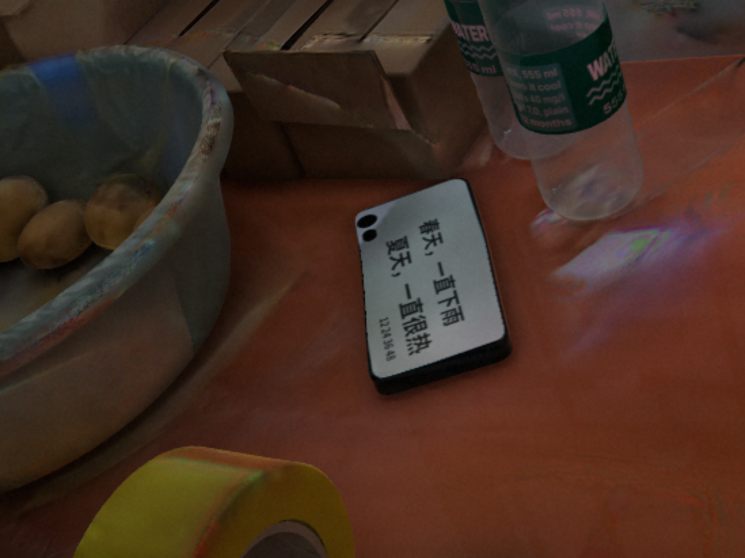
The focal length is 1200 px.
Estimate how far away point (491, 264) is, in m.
0.643
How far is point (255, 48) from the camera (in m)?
0.801
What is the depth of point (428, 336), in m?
0.611
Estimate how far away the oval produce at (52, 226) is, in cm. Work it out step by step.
Real size ≈ 4.1 cm
Edge pixels: (49, 205), (58, 265)
Size in pixels = √((58 - 49)² + (265 - 205)²) = 61 px
Depth = focal length × real size / size in pixels = 1200 × 4.1 / 61 = 80.7 cm
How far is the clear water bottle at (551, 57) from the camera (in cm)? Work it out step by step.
Real size ≈ 5.9 cm
Edge pixels: (502, 72), (613, 39)
Size in pixels = √((613 - 502)² + (72 - 39)²) = 116 px
Depth = focal length × real size / size in pixels = 1200 × 5.9 / 116 = 61.0 cm
